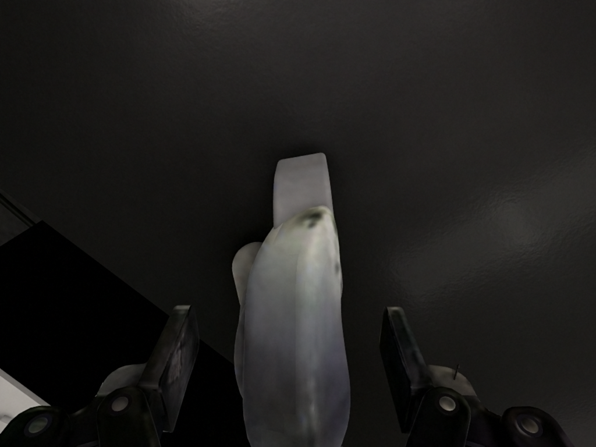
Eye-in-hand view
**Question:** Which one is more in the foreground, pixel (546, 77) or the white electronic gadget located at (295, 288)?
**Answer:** white electronic gadget located at (295, 288)

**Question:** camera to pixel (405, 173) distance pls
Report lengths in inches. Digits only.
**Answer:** 8.3

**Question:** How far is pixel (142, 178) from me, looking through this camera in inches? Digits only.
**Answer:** 8.7

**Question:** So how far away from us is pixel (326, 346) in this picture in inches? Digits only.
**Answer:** 4.8

